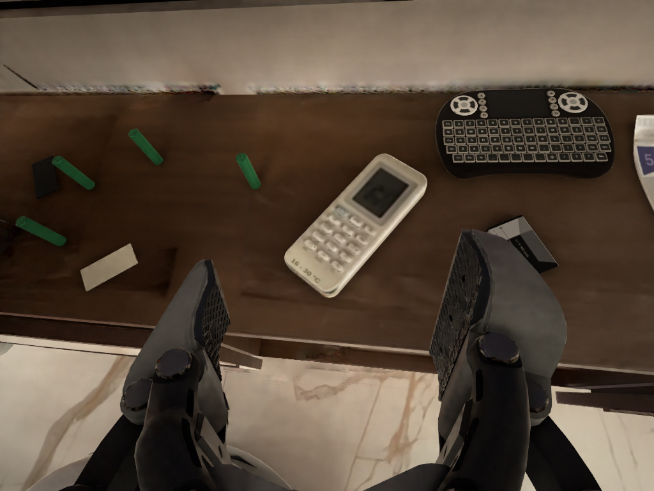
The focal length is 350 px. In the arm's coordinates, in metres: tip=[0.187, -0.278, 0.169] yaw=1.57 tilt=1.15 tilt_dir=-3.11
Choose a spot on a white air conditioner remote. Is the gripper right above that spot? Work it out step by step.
White air conditioner remote: pixel (340, 257)
Where the gripper would land: (350, 329)
Offset right in the image ≈ -0.006 m
Offset up in the image ≈ 0.053 m
Image right, in the arm's axes = (cos(yaw), sin(yaw)) = (cos(1.57), sin(1.57)) = (0.001, 1.000)
Image up, in the arm's axes = (-sin(yaw), cos(yaw)) = (-1.000, 0.001)
Move = offset right * image right + offset up * image up = -0.006 * (0.001, 1.000) + 0.053 * (-1.000, 0.001) = (-0.053, -0.006) m
Target = tip + move = (0.187, -0.278) + (-0.053, -0.006) = (0.134, -0.284) m
Distance to move = sqrt((-0.053)^2 + (-0.006)^2) = 0.053 m
Lined up (within 0.02 m)? 0.053 >= 0.02, so no
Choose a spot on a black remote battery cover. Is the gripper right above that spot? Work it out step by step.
Black remote battery cover: pixel (47, 182)
Where the gripper would land: (350, 329)
Offset right in the image ≈ -0.318 m
Offset up in the image ≈ 0.162 m
Image right, in the arm's axes = (cos(yaw), sin(yaw)) = (cos(1.57), sin(1.57)) = (0.001, 1.000)
Image up, in the arm's axes = (-sin(yaw), cos(yaw)) = (-1.000, 0.001)
Move = offset right * image right + offset up * image up = -0.318 * (0.001, 1.000) + 0.162 * (-1.000, 0.001) = (-0.162, -0.318) m
Target = tip + move = (0.187, -0.278) + (-0.162, -0.318) = (0.025, -0.596) m
Distance to move = sqrt((-0.162)^2 + (-0.318)^2) = 0.357 m
Lined up (within 0.02 m)? 0.357 >= 0.02, so no
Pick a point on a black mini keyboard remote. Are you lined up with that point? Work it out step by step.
Black mini keyboard remote: pixel (486, 139)
Where the gripper would land: (350, 329)
Offset right in the image ≈ 0.128 m
Offset up in the image ≈ 0.161 m
Image right, in the arm's axes = (cos(yaw), sin(yaw)) = (cos(1.57), sin(1.57)) = (0.001, 1.000)
Image up, in the arm's axes = (-sin(yaw), cos(yaw)) = (-1.000, 0.001)
Move = offset right * image right + offset up * image up = 0.128 * (0.001, 1.000) + 0.161 * (-1.000, 0.001) = (-0.161, 0.128) m
Target = tip + move = (0.187, -0.278) + (-0.161, 0.128) = (0.026, -0.150) m
Distance to move = sqrt((-0.161)^2 + 0.128^2) = 0.206 m
Lined up (within 0.02 m)? 0.206 >= 0.02, so no
